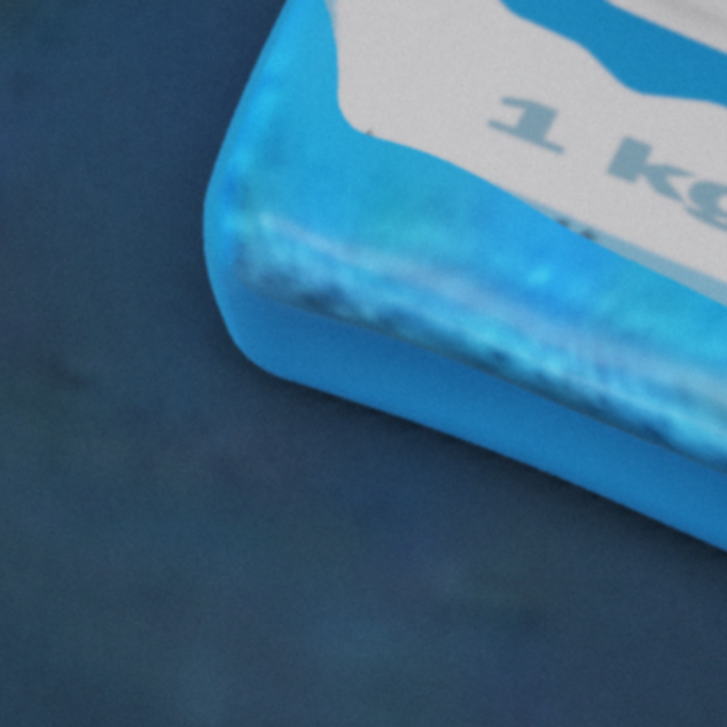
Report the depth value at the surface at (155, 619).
43 centimetres

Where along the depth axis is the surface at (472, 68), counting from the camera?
37 centimetres

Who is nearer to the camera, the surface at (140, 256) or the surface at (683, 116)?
The surface at (683, 116)

